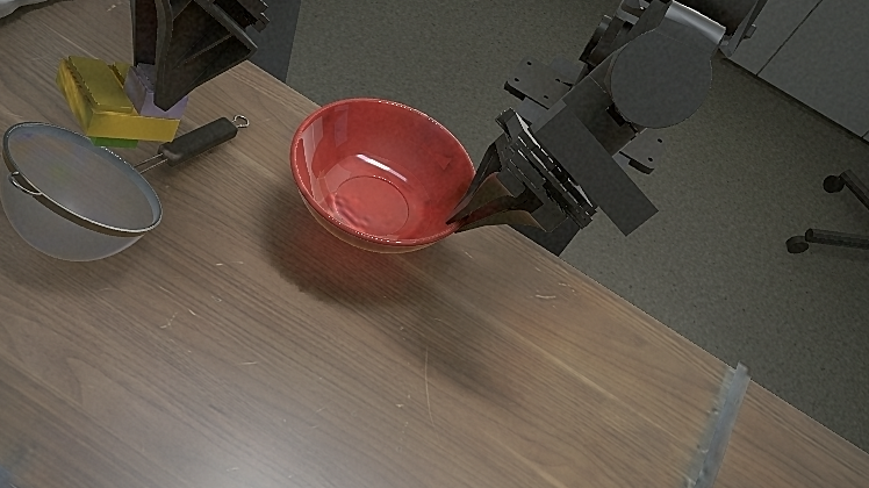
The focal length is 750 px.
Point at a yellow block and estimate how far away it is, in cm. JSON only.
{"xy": [109, 123], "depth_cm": 50.5}
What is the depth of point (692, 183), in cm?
223.3
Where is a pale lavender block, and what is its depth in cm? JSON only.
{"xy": [136, 84], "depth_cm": 51.3}
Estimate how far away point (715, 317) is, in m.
1.962
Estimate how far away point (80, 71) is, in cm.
51.2
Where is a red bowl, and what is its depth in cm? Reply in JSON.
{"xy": [370, 166], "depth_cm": 69.2}
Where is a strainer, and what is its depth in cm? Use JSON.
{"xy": [76, 201], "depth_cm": 63.4}
